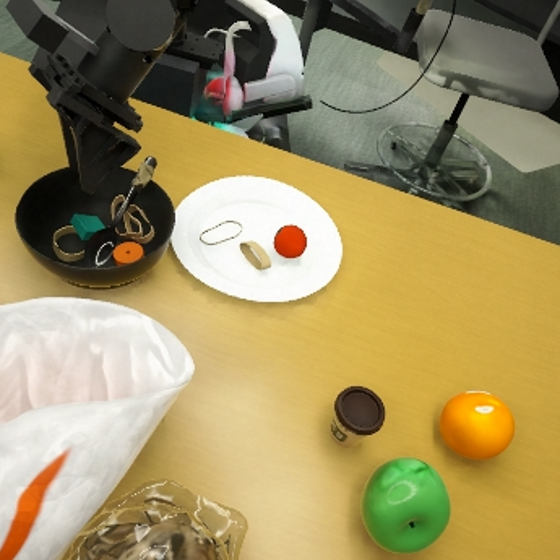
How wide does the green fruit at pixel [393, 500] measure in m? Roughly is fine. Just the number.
0.08
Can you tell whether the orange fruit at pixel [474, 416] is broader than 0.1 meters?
No.
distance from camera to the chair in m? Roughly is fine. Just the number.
1.77
